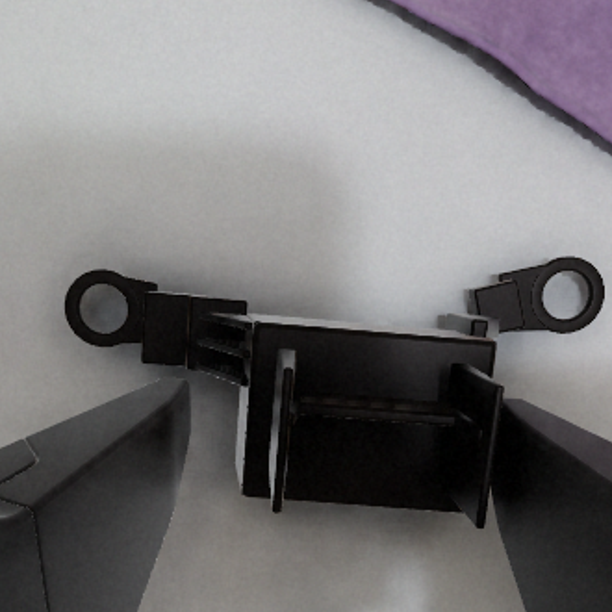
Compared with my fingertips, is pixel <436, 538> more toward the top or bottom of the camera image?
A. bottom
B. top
A
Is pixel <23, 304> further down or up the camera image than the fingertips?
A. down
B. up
B
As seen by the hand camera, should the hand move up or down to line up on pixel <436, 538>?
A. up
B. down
B
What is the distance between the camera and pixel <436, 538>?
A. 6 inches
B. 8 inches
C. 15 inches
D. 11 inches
A
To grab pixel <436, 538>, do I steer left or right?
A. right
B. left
A
